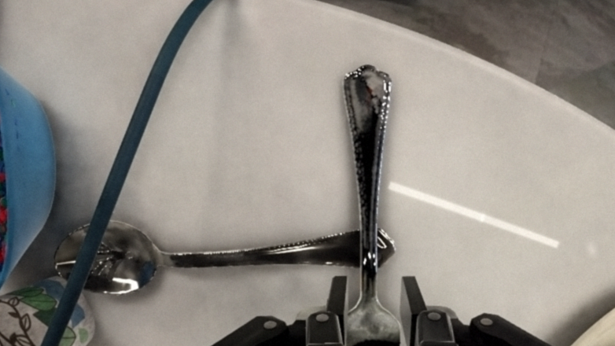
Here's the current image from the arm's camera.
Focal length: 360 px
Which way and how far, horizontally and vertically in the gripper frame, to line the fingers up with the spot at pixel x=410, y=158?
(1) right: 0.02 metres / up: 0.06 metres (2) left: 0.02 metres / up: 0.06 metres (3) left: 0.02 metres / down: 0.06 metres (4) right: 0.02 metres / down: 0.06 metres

(1) right: 0.02 metres / up: 0.06 metres

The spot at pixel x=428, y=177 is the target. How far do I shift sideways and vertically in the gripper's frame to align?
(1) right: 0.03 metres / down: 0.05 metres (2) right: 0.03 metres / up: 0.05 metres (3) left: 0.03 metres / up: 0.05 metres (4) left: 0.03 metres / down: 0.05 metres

(2) right: 0.03 metres / up: 0.05 metres

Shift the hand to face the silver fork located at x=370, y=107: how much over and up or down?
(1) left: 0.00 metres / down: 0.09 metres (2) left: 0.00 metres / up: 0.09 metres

(2) left: 0.00 metres / up: 0.09 metres

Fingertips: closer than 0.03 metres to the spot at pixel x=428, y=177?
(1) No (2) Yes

(1) No

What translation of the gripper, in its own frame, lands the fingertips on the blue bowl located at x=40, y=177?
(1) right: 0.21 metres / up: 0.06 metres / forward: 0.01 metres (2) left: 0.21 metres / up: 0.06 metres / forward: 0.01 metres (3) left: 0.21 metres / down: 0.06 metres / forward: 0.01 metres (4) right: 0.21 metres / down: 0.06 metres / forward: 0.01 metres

(2) left: 0.21 metres / up: 0.06 metres / forward: 0.01 metres

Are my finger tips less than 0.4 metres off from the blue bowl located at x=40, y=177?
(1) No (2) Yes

(2) Yes

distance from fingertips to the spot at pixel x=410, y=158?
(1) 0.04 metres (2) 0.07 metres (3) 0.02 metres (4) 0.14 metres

(2) 0.07 metres

